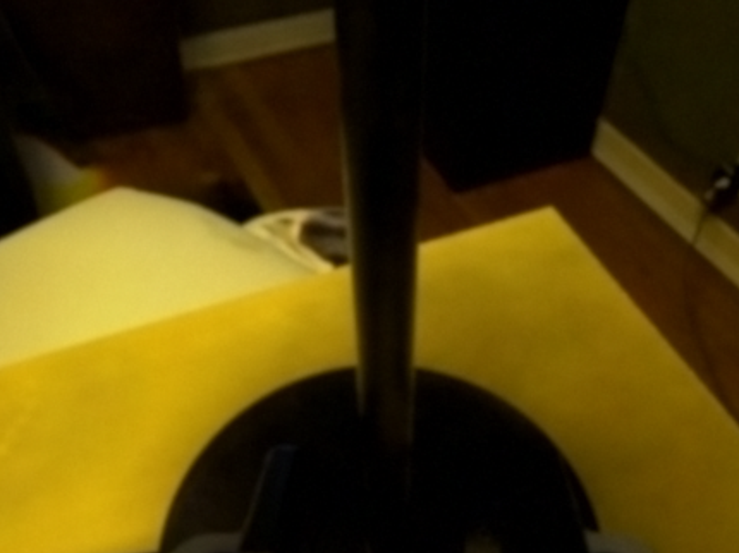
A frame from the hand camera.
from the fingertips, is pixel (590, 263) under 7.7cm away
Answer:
No.
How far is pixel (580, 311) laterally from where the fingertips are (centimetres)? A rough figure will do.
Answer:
Right: 7cm.
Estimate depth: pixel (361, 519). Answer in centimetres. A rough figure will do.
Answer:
19cm.
